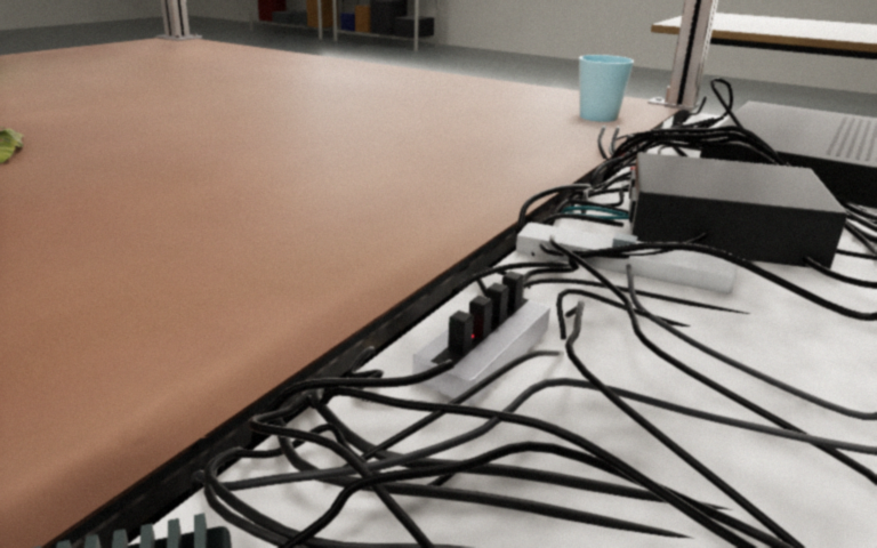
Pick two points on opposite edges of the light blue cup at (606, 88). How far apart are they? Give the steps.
True size ≈ 6.4 cm
Opposite edges: (579, 88), (625, 88)
Size in the image = 625 − 579 = 46 px
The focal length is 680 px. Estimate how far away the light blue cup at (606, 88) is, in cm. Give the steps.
Depth = focal length × true size ÷ size in the image = 680 × 6.4 ÷ 46 = 94.6 cm
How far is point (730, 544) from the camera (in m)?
0.297
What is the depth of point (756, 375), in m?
0.409
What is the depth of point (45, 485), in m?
0.307
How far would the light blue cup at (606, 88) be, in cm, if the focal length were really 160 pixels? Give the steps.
Depth = focal length × true size ÷ size in the image = 160 × 6.4 ÷ 46 = 22.3 cm
